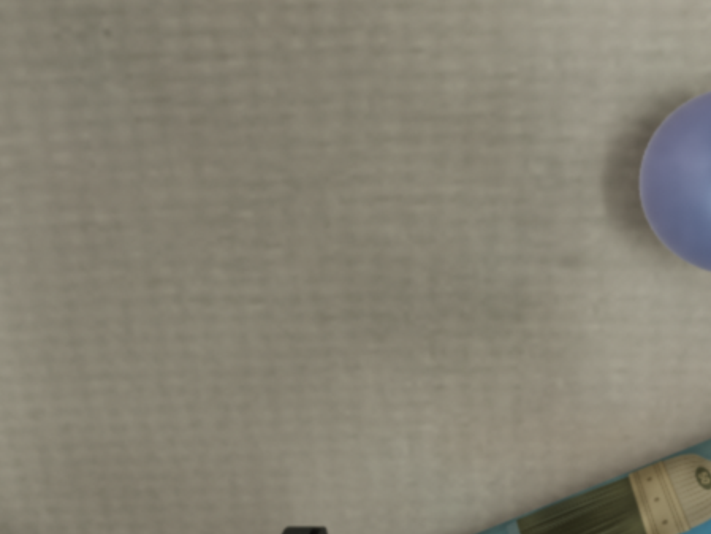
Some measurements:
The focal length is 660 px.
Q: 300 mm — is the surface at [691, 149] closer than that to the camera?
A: yes
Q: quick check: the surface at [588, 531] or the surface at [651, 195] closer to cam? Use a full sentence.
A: Comparing the surface at [588, 531] with the surface at [651, 195], the nearer to the camera is the surface at [651, 195].
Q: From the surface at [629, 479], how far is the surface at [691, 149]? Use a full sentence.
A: The actual distance between the surface at [629, 479] and the surface at [691, 149] is close to 154 mm.
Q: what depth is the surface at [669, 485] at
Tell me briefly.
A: The surface at [669, 485] is at a depth of 250 mm.
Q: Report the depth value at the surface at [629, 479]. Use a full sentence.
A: In this image, the depth of the surface at [629, 479] is roughly 267 mm.
